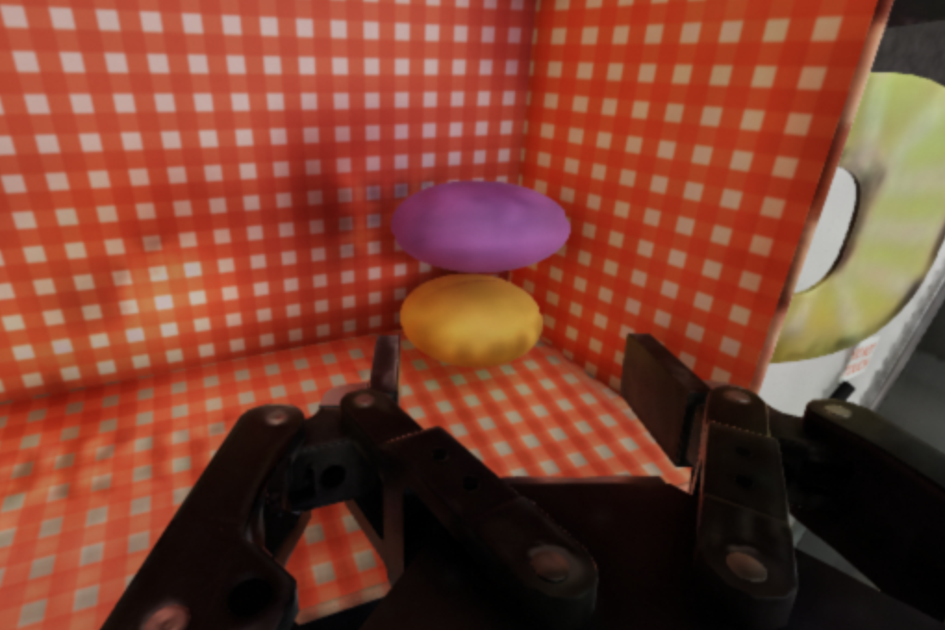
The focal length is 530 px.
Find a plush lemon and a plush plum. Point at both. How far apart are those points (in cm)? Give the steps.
Plush lemon: pixel (510, 314), depth ≈ 18.5 cm
Plush plum: pixel (517, 225), depth ≈ 16.3 cm
Gap across the image ≈ 2.9 cm
Depth gap = 18.5 - 16.3 = 2.2 cm
Total distance = sqrt(gap across the image^2 + depth gap^2) = sqrt(2.9^2 + 2.2^2) = 3.6 cm
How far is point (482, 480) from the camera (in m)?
0.086
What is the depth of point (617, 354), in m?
0.194
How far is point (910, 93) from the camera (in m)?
0.127
